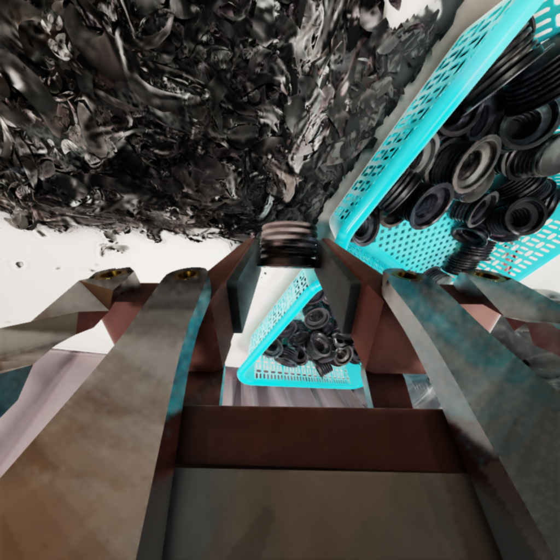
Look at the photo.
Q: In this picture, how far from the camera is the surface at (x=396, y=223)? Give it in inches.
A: 7.1 inches
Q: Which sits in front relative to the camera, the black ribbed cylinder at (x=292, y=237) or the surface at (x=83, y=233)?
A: the black ribbed cylinder at (x=292, y=237)
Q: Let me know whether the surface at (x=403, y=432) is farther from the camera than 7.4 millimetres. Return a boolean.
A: true
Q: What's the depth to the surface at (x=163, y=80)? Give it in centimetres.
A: 8.0 centimetres
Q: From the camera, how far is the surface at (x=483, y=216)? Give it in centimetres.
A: 20.8 centimetres
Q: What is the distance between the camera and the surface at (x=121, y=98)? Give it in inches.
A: 3.6 inches
